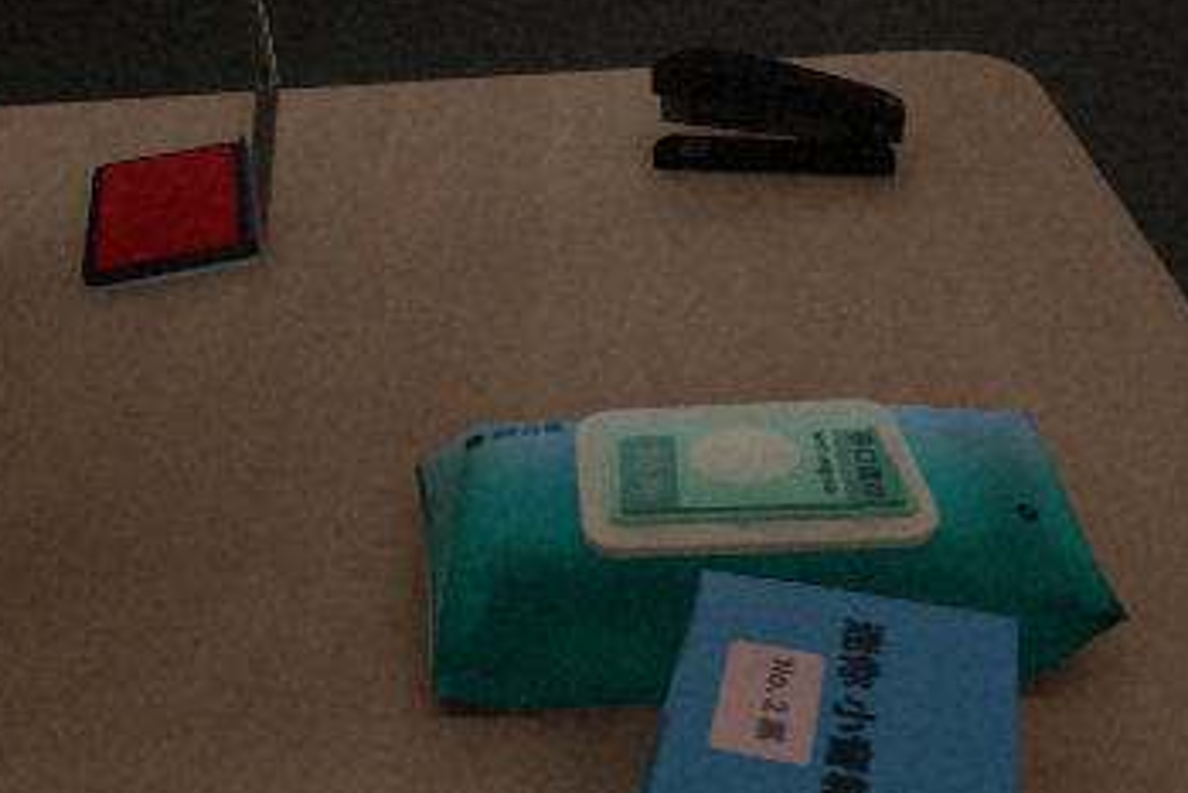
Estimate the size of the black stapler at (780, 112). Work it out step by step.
Real size ≈ 11.6 cm
Endpoints: (660, 109), (904, 116)
Size in the image = √((904 − 660)² + (116 − 109)²) = 244 px
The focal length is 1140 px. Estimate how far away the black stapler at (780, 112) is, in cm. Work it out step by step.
Depth = focal length × real size ÷ size in the image = 1140 × 11.6 ÷ 244 = 54.2 cm
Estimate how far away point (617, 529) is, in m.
0.32
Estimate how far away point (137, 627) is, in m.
0.37
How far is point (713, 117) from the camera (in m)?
0.56
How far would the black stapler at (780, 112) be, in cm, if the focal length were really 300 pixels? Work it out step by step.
Depth = focal length × real size ÷ size in the image = 300 × 11.6 ÷ 244 = 14.3 cm
